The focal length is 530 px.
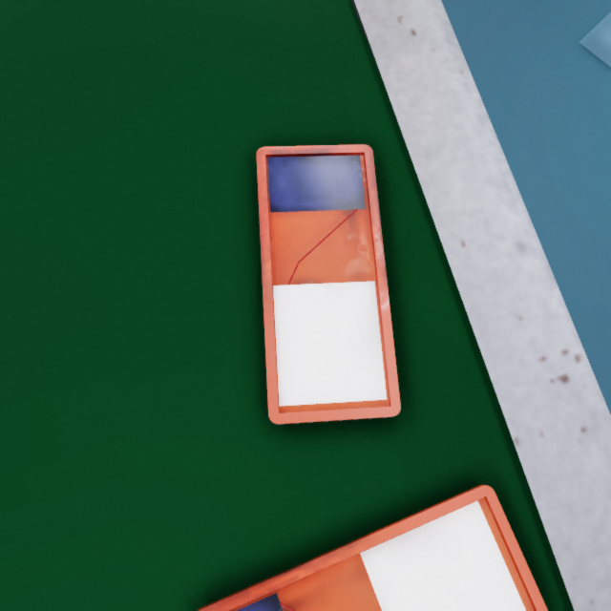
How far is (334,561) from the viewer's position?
0.195 meters

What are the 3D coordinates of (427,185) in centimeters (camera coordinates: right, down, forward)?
(5.6, -5.5, 24.2)

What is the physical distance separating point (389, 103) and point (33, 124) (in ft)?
0.549

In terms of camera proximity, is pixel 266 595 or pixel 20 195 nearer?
pixel 266 595

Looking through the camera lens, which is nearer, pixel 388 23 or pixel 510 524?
pixel 510 524

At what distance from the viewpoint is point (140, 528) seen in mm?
202

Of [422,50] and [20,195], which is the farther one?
[422,50]

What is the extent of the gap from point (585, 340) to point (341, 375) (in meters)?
0.108

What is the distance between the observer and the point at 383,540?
0.648ft

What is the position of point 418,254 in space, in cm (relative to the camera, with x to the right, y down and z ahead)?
(5.1, -2.3, 23.8)

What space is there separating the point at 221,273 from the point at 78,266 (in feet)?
0.199

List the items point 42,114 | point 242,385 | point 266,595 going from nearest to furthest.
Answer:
point 266,595 < point 242,385 < point 42,114

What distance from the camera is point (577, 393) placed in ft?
0.726

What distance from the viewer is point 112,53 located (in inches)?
10.04

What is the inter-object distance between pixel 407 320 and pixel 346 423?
0.171 feet

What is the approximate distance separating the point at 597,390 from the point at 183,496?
0.175 m

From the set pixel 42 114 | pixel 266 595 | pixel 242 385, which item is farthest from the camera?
pixel 42 114

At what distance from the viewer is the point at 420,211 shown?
0.244 m

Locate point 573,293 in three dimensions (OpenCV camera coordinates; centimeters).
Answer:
(11.8, -0.5, 23.3)

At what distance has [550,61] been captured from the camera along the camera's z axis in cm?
26.4

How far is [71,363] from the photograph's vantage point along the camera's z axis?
0.216 m

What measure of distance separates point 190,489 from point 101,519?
0.035 metres

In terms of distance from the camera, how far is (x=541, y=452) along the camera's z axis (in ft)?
0.702
